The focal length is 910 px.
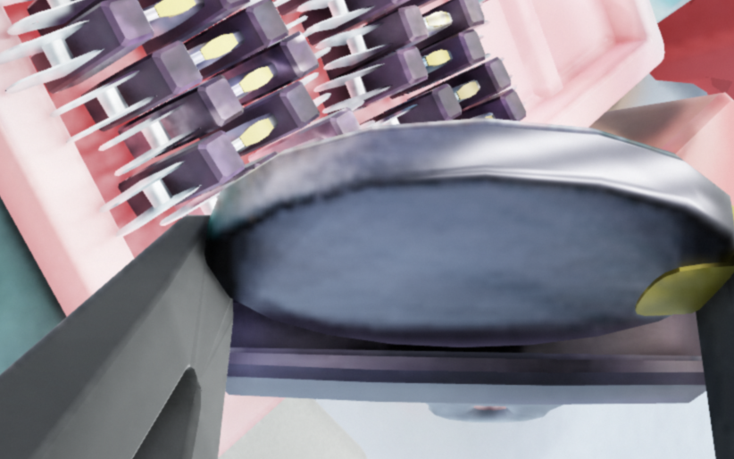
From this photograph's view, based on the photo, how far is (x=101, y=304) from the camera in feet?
0.24

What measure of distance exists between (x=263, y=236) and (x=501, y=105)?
38.1 cm

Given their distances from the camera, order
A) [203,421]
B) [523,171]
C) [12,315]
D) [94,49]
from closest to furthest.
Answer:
[523,171] < [203,421] < [94,49] < [12,315]

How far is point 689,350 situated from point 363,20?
327 millimetres

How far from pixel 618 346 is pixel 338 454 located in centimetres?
102.8

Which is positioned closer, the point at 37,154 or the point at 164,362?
the point at 164,362

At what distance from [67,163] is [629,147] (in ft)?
0.92

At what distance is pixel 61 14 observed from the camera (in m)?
0.31

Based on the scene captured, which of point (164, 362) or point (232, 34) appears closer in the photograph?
point (164, 362)

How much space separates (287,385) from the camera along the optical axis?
110 millimetres

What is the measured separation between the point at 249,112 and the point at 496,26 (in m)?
0.24

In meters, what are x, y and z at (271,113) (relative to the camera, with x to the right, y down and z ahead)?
(-0.037, -0.045, 0.356)

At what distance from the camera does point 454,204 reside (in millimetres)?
71

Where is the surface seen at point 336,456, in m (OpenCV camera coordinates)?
(-0.036, 0.270, 1.105)

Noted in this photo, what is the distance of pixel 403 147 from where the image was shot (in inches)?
2.71

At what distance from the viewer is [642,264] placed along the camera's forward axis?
81mm

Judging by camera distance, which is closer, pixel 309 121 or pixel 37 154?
pixel 37 154

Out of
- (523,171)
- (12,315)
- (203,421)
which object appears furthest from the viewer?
(12,315)

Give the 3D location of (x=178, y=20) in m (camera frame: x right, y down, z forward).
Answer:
(-0.068, -0.076, 0.334)

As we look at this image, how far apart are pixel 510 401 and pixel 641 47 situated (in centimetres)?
56.9

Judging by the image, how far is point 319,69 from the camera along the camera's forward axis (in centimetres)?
44.9

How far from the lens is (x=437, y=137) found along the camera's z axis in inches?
2.70

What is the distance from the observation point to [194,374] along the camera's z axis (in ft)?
0.28
